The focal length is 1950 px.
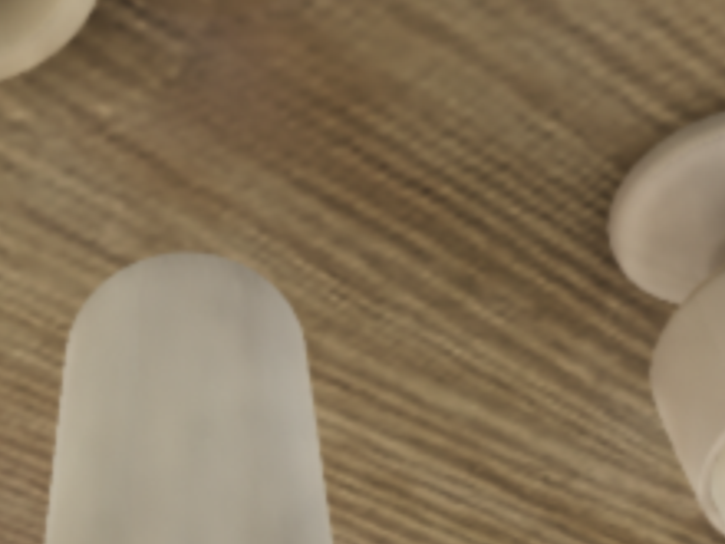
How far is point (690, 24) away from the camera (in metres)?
0.311

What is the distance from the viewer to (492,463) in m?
0.378

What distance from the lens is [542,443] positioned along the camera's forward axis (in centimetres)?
37.7

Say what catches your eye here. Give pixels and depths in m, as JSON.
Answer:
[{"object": "tall thick wooden cylinder", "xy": [202, 466], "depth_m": 0.186}, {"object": "wooden egg cup", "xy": [713, 186], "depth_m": 0.324}]

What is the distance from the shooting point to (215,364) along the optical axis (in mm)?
206

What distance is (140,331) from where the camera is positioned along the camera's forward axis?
21.4cm

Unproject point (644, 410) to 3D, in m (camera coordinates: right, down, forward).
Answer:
(0.053, 0.026, 0.376)

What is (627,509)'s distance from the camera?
0.397 meters

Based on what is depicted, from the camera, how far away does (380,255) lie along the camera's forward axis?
0.334 m

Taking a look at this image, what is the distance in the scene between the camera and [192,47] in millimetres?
295
